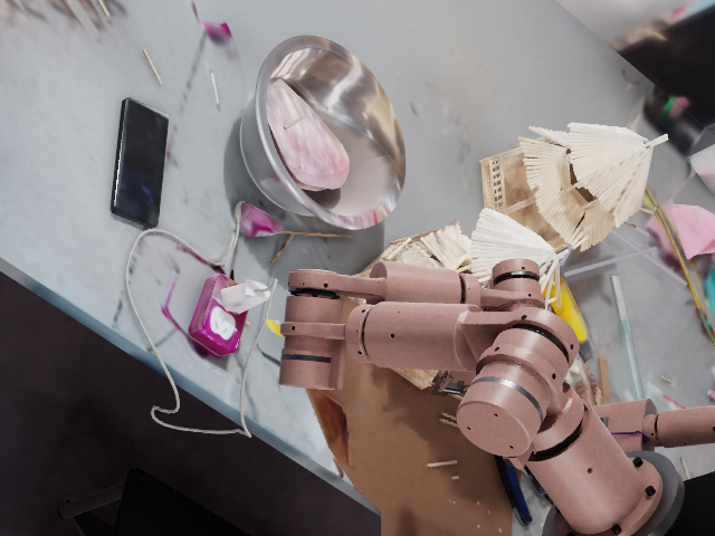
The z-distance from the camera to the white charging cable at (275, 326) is 311 centimetres.
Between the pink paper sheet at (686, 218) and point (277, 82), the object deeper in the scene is the pink paper sheet at (686, 218).
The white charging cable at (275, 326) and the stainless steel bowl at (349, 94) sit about 43 centimetres from each other.
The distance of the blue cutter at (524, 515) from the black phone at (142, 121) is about 79 centimetres.
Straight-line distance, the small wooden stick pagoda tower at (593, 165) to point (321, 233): 43 centimetres.
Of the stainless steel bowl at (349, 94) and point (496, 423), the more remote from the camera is the stainless steel bowl at (349, 94).
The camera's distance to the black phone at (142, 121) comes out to 319 centimetres.
